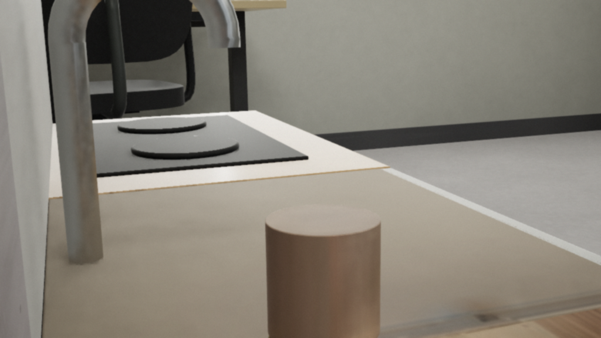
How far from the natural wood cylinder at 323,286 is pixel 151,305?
~129mm
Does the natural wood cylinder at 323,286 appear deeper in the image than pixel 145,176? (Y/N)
N
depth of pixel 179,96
~2021mm
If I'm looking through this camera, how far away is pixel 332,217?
~171mm
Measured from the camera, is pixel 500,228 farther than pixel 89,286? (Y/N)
Y
